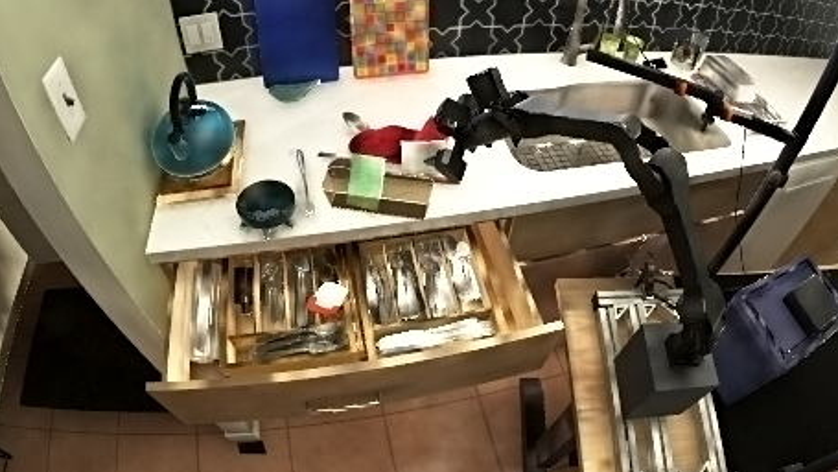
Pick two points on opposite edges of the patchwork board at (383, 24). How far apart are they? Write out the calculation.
Real size ≈ 22.9 cm
Endpoints: (350, 26), (429, 22)
Size in the image = sqrt((429 - 350)^2 + (26 - 22)^2) = 79 px
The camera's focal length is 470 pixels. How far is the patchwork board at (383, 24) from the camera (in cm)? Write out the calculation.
Distance = focal length * real size / size in the image = 470 * 22.9 / 79 = 136.2 cm
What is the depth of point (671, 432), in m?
0.815
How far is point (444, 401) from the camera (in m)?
1.541
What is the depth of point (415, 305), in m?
1.011
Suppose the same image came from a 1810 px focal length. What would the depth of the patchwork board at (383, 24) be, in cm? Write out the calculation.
Distance = focal length * real size / size in the image = 1810 * 22.9 / 79 = 524.7 cm
